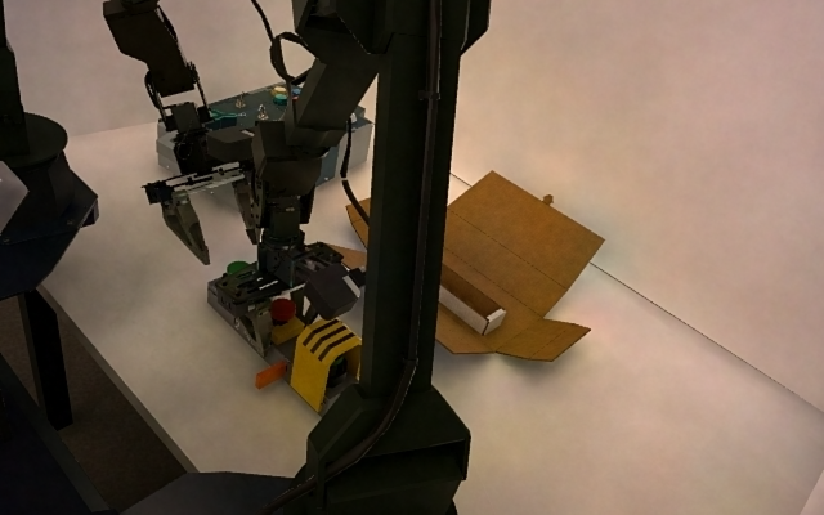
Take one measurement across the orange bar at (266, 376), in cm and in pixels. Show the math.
True size ≈ 4.1 cm
Edge pixels: (255, 383), (286, 365)
Apparent size = sqrt((286 - 255)^2 + (383 - 365)^2) = 36 px
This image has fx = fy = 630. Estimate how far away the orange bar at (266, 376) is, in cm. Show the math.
Distance from the camera = focal length * true size / apparent size = 630 * 4.1 / 36 = 71.8 cm
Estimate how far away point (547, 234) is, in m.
1.024
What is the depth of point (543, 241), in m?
1.019
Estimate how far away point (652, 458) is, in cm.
77.8
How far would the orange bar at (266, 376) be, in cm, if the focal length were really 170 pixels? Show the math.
Distance from the camera = focal length * true size / apparent size = 170 * 4.1 / 36 = 19.4 cm
